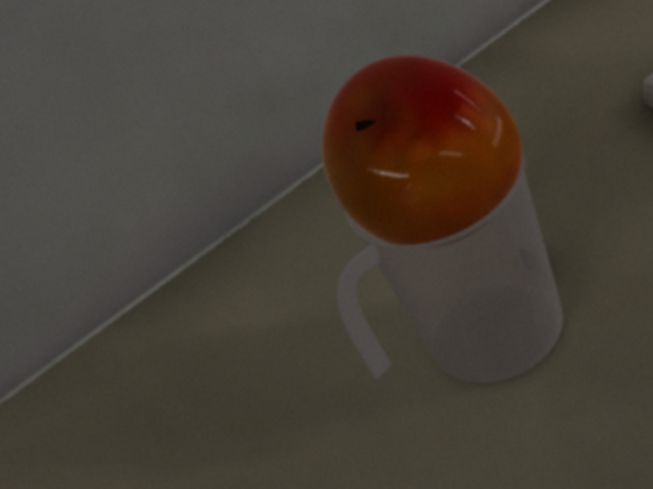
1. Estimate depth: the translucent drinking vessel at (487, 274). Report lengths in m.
0.440m.
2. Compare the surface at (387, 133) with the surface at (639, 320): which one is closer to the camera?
The surface at (387, 133).
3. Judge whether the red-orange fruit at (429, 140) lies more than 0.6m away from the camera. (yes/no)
No.
